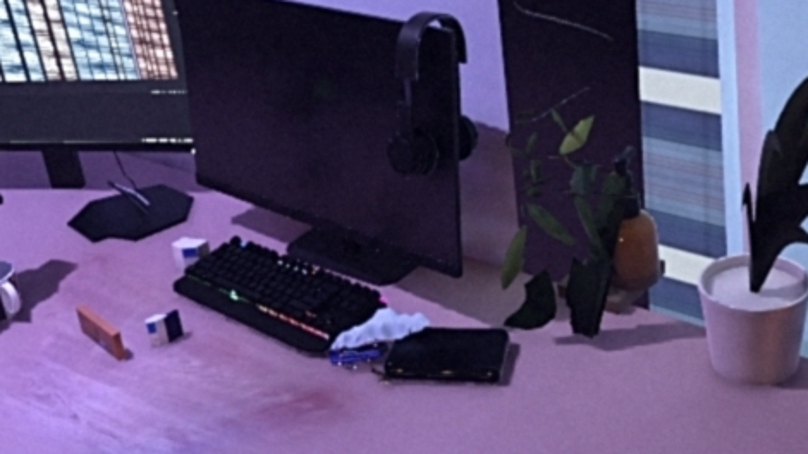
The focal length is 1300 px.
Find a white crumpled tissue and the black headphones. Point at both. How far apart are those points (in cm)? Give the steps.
White crumpled tissue: at (375, 329), depth ≈ 188.2 cm
Black headphones: at (418, 162), depth ≈ 177.9 cm
Gap in the image plane ≈ 24.4 cm
Depth gap = 188.2 - 177.9 = 10.3 cm
Straight-line distance = √(gap in the image plane² + depth gap²) = √(24.4² + 10.3²) = 26.5 cm
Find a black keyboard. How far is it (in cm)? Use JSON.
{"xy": [299, 306], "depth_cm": 198.3}
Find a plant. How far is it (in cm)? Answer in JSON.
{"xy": [762, 325], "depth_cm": 163.1}
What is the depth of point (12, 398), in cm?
195.3
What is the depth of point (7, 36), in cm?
238.2
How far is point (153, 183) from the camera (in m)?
2.54
